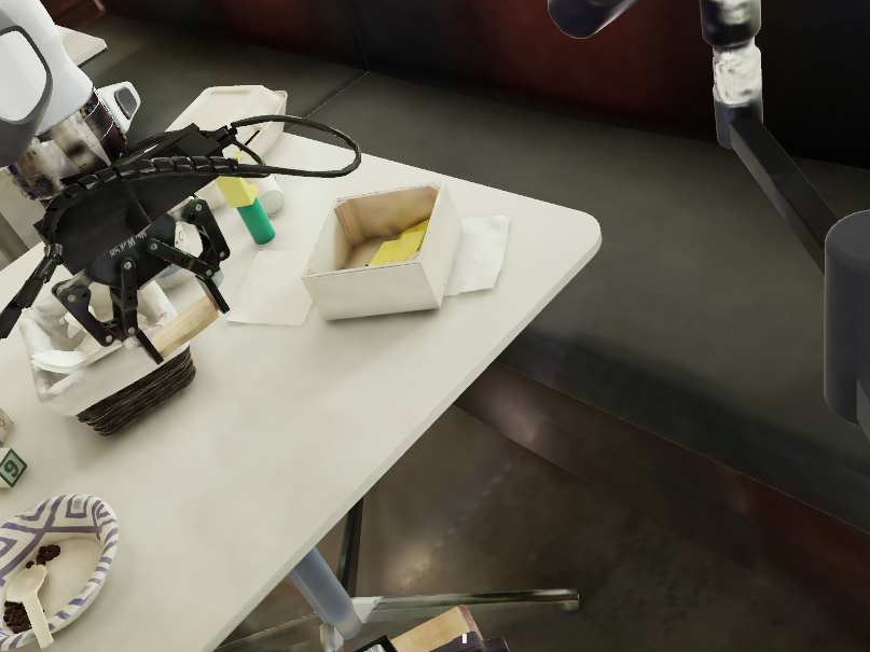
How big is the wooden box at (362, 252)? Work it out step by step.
Actual size: about 15.8 cm
Opposite edges: (309, 259), (458, 242)
Size in pixels = sqrt((458 - 309)^2 + (259 - 242)^2) = 150 px
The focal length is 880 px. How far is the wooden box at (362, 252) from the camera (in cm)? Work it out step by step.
Depth = focal length * actual size / size in pixels = 880 * 15.8 / 150 = 92.7 cm
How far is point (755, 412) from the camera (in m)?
0.993
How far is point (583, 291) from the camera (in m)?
1.231
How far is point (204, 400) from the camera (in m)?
0.899
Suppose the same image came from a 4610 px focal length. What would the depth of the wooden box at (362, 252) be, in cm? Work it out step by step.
Depth = focal length * actual size / size in pixels = 4610 * 15.8 / 150 = 485.6 cm
